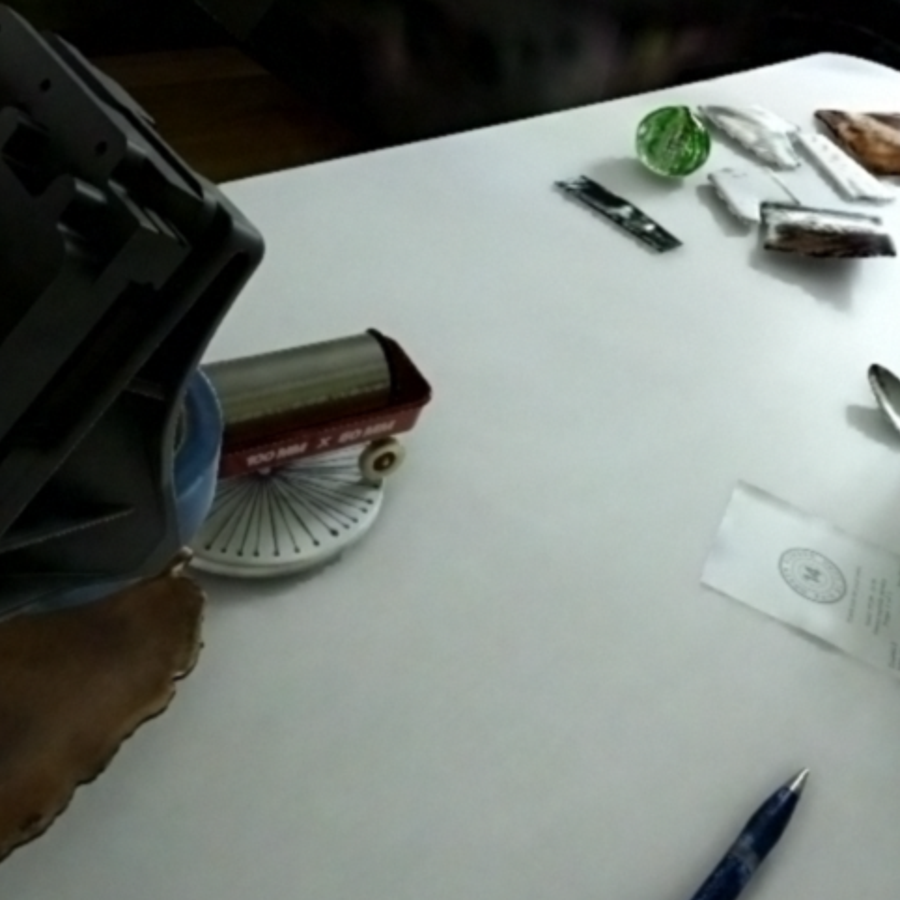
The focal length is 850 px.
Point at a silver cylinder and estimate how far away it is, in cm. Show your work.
Pixel: (314, 396)
Edge pixels: (293, 347), (311, 423)
Size in the image = √((311 - 293)² + (423 - 347)²) = 78 px
True size ≈ 3.1 cm
Depth = focal length × true size / size in the image = 850 × 3.1 / 78 = 33.8 cm
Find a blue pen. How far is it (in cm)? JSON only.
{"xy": [742, 857], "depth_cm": 28.2}
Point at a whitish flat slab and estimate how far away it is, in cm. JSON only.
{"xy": [740, 183], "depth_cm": 72.2}
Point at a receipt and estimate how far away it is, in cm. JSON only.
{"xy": [843, 605], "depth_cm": 39.3}
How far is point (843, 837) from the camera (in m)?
0.308
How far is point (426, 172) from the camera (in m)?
0.629
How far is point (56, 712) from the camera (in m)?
0.241
